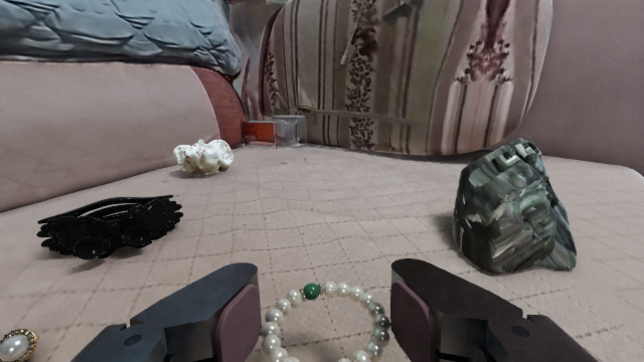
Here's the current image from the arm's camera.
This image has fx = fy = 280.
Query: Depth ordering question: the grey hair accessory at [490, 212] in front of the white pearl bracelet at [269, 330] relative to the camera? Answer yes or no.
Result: no
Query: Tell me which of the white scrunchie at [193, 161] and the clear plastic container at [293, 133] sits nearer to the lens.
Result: The closer one is the white scrunchie.
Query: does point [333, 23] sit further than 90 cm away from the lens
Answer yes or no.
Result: no
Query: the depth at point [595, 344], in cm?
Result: It's about 16.9 cm away.
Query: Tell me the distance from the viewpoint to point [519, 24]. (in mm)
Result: Estimated at 440 mm.
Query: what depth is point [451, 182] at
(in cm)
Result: It's 42.6 cm away.
